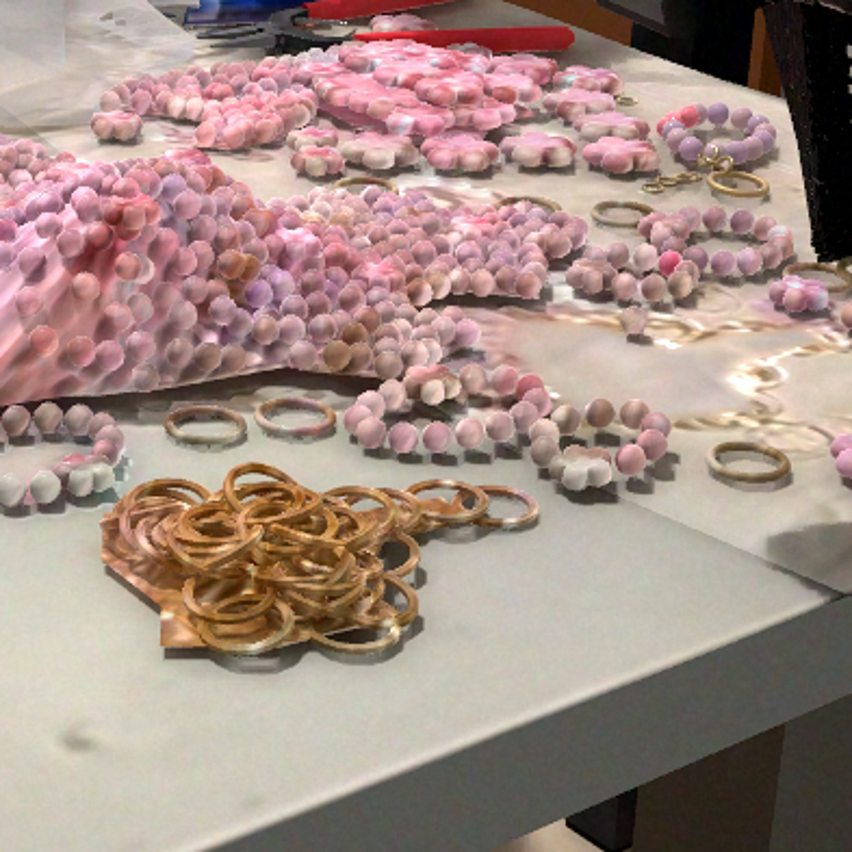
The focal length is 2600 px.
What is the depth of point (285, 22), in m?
1.054
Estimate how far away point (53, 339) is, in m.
0.715
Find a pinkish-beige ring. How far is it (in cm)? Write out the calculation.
Pixel: (274, 430)
Opposite edges: (253, 417), (335, 417)
Apparent size = 335 - 253 = 82 px
Physical size ≈ 2.3 cm
Distance from the camera = focal length × physical size / apparent size = 2600 × 2.3 / 82 = 72.9 cm
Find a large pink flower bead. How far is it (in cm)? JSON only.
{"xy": [521, 148], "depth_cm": 92.1}
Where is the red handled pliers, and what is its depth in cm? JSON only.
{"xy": [254, 37], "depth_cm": 103.5}
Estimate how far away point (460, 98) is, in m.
0.955
